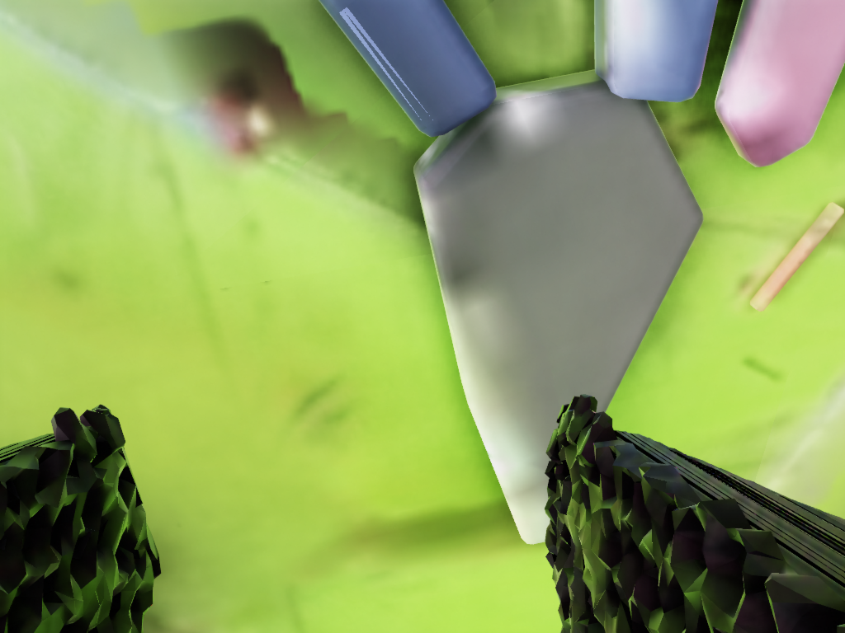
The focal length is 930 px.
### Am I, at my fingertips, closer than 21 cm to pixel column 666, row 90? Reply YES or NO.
YES

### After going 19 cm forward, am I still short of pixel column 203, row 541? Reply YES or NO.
NO

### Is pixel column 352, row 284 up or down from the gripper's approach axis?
Down

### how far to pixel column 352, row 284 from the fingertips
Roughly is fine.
10 cm

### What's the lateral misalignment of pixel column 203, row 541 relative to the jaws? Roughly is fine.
Left 4 cm

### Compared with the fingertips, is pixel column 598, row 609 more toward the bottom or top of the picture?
Bottom

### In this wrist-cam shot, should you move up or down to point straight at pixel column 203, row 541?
Down

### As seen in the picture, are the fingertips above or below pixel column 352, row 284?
Below

